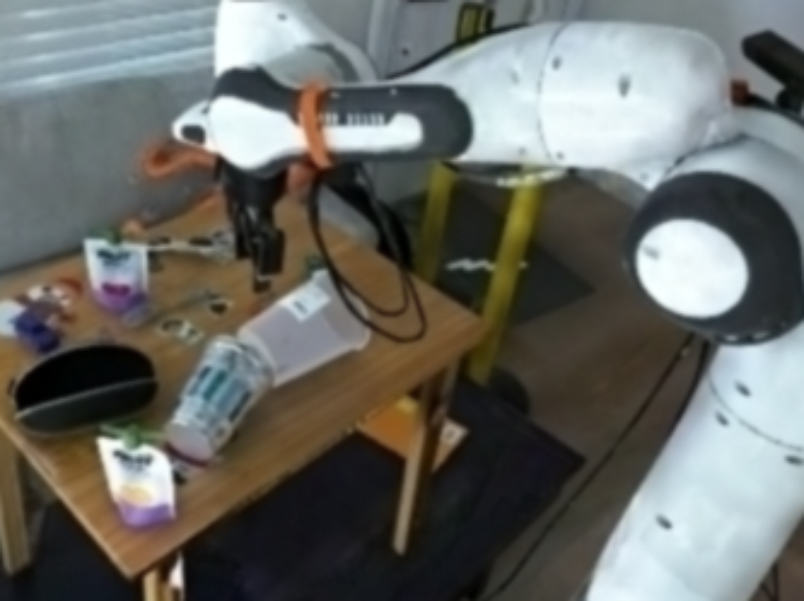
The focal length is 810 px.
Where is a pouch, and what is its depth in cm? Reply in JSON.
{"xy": [126, 454], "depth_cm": 80.5}
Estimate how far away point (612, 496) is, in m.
2.138
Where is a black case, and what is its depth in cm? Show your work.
Pixel: (63, 382)
Endpoints: (14, 406), (154, 366)
Span in pixels = √((154 − 14)² + (406 − 366)²) = 146 px
True span ≈ 16.5 cm
Distance from the camera = focal length × true span ÷ span in pixels = 810 × 16.5 ÷ 146 = 91.5 cm
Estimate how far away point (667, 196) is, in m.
0.512
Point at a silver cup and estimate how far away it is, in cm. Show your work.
Pixel: (213, 413)
Endpoints: (171, 445), (253, 348)
Span in pixels = √((253 − 171)² + (445 − 348)²) = 127 px
True span ≈ 14.4 cm
Distance from the camera = focal length × true span ÷ span in pixels = 810 × 14.4 ÷ 127 = 91.8 cm
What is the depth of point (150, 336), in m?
1.089
